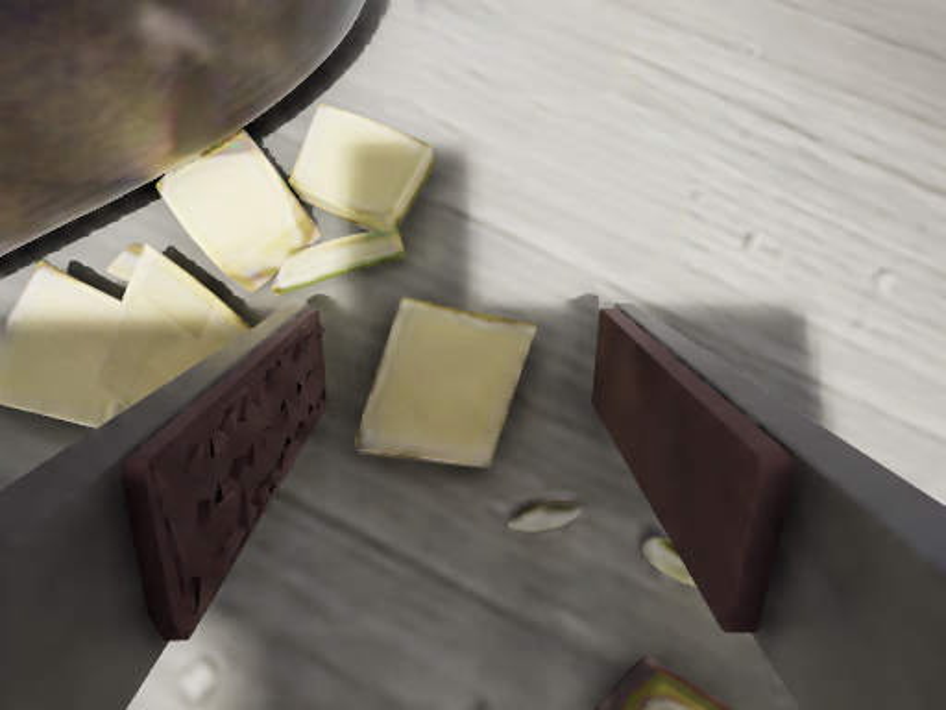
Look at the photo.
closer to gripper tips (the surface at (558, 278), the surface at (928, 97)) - the surface at (558, 278)
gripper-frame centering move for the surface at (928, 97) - 120 millimeters right; 52 millimeters up
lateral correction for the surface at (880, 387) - right
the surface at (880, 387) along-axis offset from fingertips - 10 millimeters
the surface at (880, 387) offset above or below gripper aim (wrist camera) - 11 millimeters down
